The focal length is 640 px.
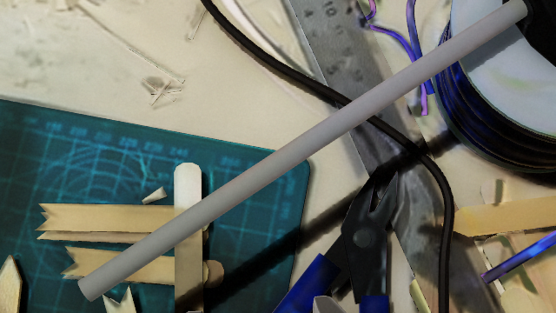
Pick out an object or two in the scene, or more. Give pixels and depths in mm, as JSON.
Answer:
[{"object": "wooden stick", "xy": [215, 270], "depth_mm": 232}, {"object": "black power cord", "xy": [446, 188], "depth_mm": 231}, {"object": "blue pliers", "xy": [345, 263], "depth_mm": 226}]

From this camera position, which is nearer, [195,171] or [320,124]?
[320,124]

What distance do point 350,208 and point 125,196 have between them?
0.085 m

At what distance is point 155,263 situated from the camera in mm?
230

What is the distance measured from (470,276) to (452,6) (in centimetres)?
9.6

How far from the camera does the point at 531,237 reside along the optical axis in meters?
0.238

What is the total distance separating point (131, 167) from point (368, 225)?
0.093 meters

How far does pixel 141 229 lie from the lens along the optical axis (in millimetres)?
234

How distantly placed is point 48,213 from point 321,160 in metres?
0.105

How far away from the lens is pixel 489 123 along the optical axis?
0.218 metres

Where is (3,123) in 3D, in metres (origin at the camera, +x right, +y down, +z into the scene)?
(-0.108, -0.013, 0.249)

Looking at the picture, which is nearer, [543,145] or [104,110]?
[543,145]

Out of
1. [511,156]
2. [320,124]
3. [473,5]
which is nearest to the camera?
[320,124]

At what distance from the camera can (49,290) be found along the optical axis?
23.3 centimetres

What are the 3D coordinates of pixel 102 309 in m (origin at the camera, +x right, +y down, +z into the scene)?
(-0.064, 0.056, 0.232)

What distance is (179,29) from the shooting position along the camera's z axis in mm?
261

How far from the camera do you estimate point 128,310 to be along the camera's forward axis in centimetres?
22.5

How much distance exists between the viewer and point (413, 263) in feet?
0.757
